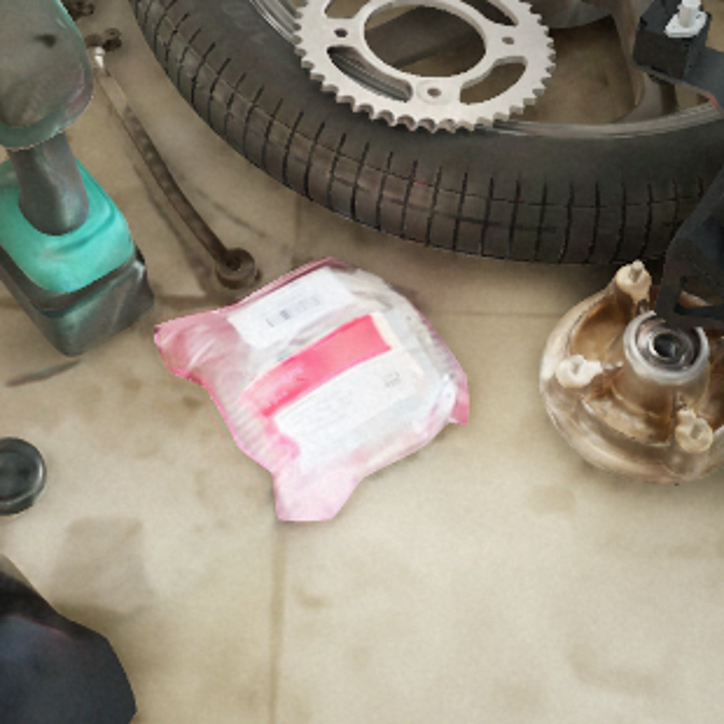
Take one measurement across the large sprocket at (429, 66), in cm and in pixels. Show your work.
Physical size: about 16.0 cm
Endpoints: (301, 66), (555, 66)
Apparent size = 555 - 301 = 254 px
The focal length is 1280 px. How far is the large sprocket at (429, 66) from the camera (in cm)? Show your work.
Depth = focal length * physical size / apparent size = 1280 * 16.0 / 254 = 80.6 cm
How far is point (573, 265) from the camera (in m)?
0.803
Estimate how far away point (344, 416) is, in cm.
74.4
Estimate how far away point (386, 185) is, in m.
0.766
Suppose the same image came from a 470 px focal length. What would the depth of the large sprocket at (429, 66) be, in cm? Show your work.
Depth = focal length * physical size / apparent size = 470 * 16.0 / 254 = 29.6 cm
